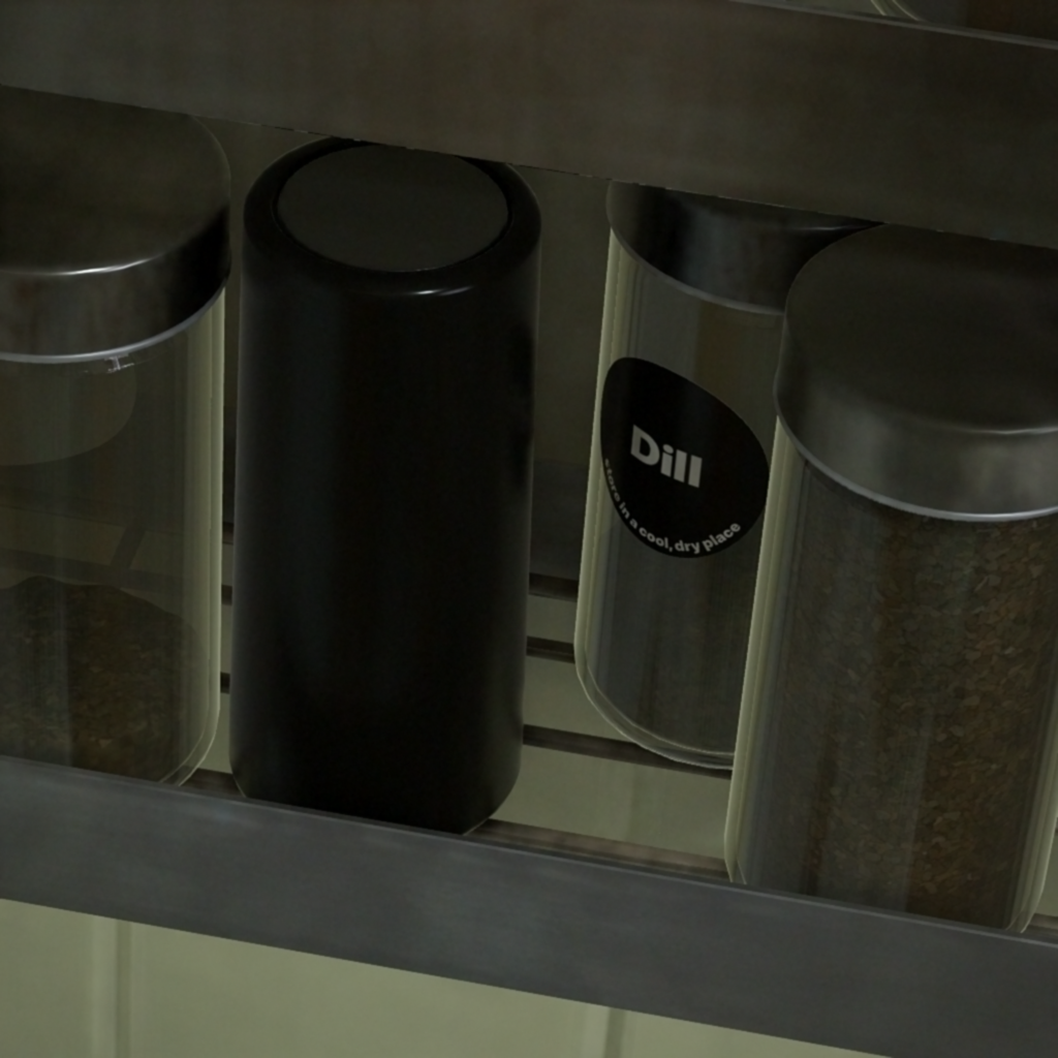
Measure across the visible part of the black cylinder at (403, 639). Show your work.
Actual size ≈ 3.9 cm
Opposite edges: (231, 633), (526, 644)
Size in pixels = √((526 - 231)² + (644 - 633)²) = 295 px
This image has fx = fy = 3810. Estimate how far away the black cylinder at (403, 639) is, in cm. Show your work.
Depth = focal length · actual size / size in pixels = 3810 · 3.9 / 295 = 50.4 cm
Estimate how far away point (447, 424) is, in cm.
46.9
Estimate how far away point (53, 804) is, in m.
0.500
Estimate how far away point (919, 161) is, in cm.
41.6
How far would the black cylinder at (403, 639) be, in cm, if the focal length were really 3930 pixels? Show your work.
Depth = focal length · actual size / size in pixels = 3930 · 3.9 / 295 = 52.0 cm
